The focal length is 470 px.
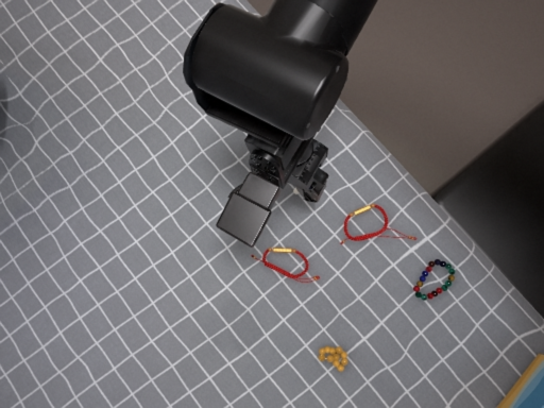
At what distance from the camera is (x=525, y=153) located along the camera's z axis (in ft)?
3.51

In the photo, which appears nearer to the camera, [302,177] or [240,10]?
[240,10]

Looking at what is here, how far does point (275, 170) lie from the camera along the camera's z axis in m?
0.48

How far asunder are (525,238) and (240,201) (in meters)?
0.79

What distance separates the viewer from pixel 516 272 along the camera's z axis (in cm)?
103.0

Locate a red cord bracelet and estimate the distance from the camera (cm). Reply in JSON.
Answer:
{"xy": [357, 238], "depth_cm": 78.0}

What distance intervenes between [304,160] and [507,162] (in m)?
0.72

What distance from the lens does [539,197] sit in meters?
1.05

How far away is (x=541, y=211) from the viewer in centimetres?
104.5

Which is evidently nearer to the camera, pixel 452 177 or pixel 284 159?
pixel 284 159

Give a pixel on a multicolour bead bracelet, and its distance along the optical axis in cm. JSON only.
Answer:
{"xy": [432, 293], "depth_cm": 75.0}

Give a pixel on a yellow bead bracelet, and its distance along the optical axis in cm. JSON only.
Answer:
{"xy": [339, 350], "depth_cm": 74.5}

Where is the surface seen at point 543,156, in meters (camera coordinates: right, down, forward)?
(0.612, -0.107, 1.064)

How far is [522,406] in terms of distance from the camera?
0.65 metres

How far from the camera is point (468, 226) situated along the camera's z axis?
105.6cm

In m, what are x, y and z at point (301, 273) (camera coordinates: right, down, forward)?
(0.048, 0.115, 0.780)

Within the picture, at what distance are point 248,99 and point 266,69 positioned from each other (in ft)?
0.10

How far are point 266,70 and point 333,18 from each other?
0.07 meters

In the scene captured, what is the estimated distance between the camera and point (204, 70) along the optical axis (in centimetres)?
38.3

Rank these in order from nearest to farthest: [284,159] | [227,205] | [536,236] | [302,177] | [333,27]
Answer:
1. [333,27]
2. [284,159]
3. [227,205]
4. [302,177]
5. [536,236]
